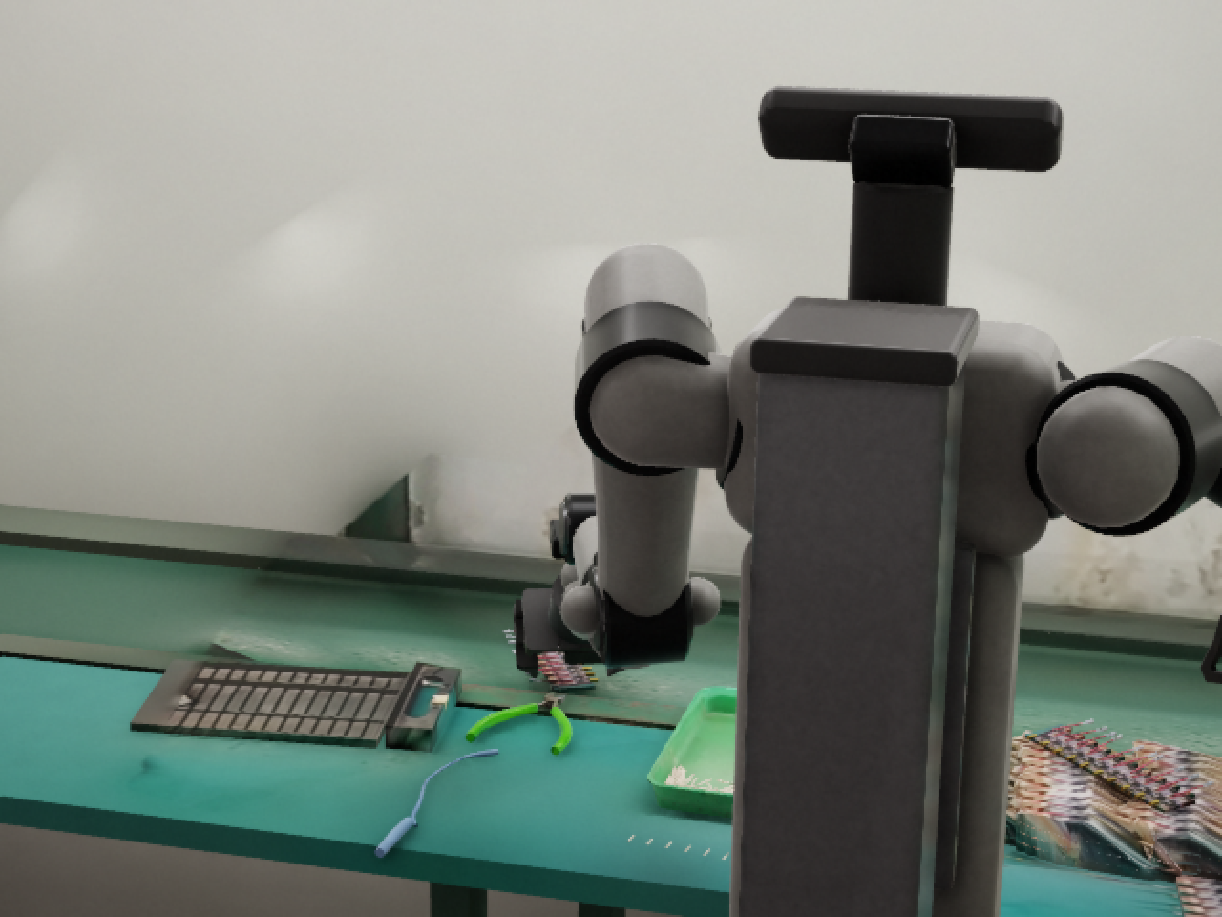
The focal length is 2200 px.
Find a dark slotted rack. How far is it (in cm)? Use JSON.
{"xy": [245, 707], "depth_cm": 198.4}
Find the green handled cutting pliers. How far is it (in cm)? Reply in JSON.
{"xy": [531, 707], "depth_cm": 199.4}
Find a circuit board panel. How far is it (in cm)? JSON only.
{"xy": [1072, 746], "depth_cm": 182.8}
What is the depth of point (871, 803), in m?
1.220
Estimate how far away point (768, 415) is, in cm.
117.8
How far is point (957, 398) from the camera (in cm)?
120.8
